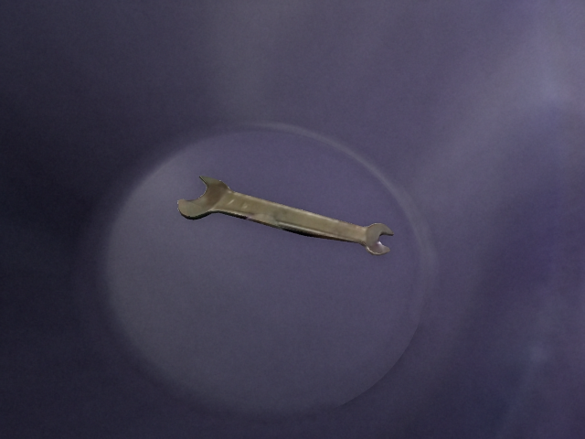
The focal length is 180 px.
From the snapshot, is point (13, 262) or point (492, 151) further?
point (492, 151)

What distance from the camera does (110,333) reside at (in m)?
0.061

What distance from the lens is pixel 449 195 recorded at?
4.01 inches

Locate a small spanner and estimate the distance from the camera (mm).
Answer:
(255, 210), 101 mm

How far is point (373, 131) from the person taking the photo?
0.137m

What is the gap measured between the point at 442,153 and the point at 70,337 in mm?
180

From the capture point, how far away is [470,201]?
0.091 metres

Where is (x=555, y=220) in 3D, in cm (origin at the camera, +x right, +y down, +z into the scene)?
(9.0, 0.0, 6.1)

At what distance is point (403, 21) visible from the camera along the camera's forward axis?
0.109 metres

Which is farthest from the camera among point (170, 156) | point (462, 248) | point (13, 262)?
point (170, 156)

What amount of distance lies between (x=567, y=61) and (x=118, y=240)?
199mm

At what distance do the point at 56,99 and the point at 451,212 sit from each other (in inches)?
7.59

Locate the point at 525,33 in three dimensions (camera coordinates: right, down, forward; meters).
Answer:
(0.103, -0.082, 0.079)

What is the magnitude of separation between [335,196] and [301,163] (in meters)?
0.038

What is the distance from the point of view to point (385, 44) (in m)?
0.117

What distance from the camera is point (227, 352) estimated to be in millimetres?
65

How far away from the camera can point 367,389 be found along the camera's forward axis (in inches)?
2.51
